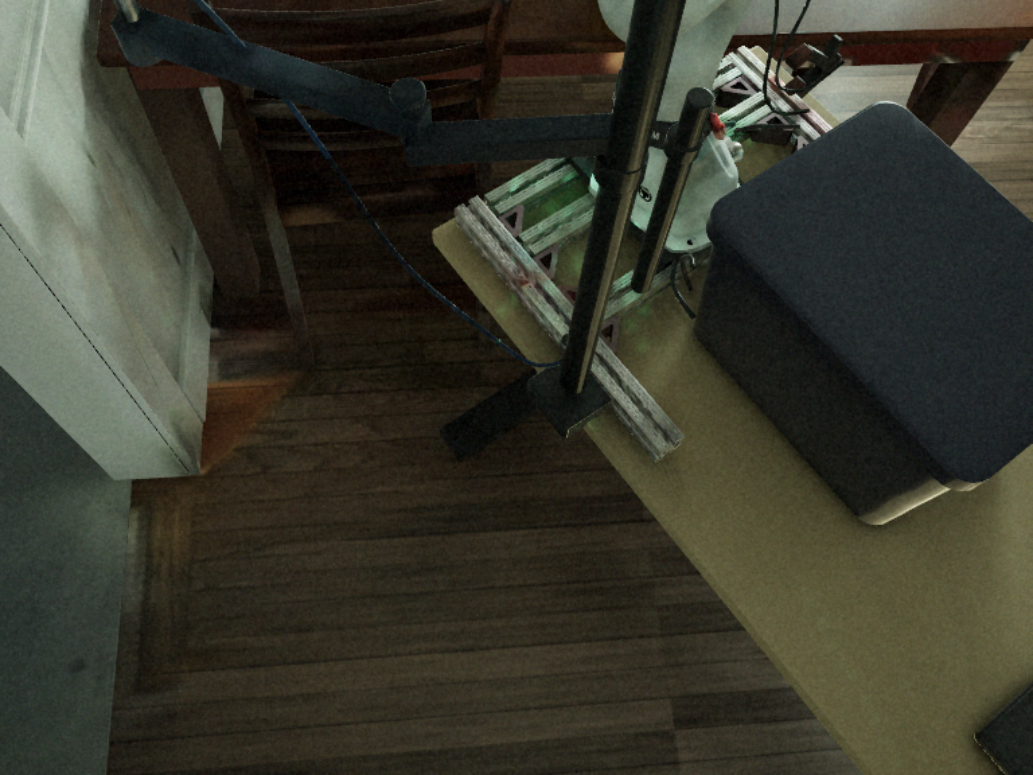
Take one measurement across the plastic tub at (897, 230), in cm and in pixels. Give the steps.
True size ≈ 38.4 cm
Edge pixels: (765, 170), (1019, 453)
Size in pixels = √((1019 - 765)² + (453 - 170)²) = 380 px
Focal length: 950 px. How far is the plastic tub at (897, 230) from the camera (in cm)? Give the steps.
Distance from the camera = focal length · true size / size in pixels = 950 · 38.4 / 380 = 96.0 cm
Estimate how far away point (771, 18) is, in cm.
147.8
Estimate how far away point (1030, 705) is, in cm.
101.5
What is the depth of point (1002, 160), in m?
2.353
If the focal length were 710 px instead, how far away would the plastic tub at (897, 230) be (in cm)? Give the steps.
Distance from the camera = focal length · true size / size in pixels = 710 · 38.4 / 380 = 71.7 cm
